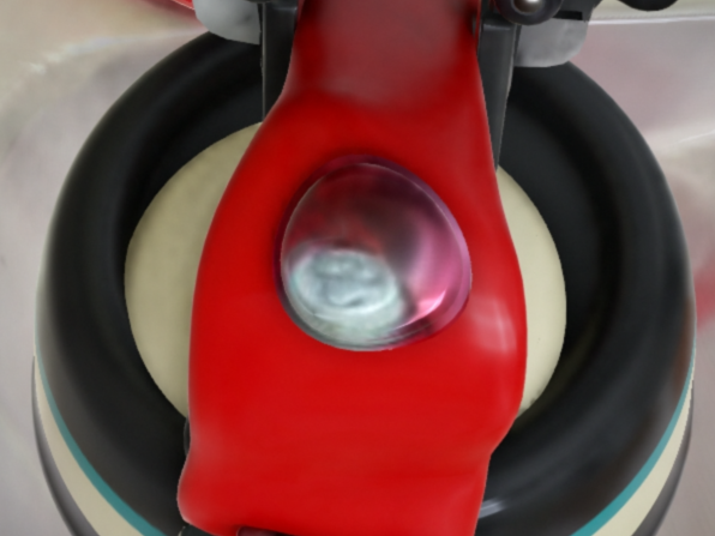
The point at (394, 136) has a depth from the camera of 24.4 centimeters.
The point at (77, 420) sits 32.3 centimeters from the camera.
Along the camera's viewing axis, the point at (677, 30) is 54.7 centimeters out.
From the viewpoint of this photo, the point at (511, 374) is 24.2 centimeters away.
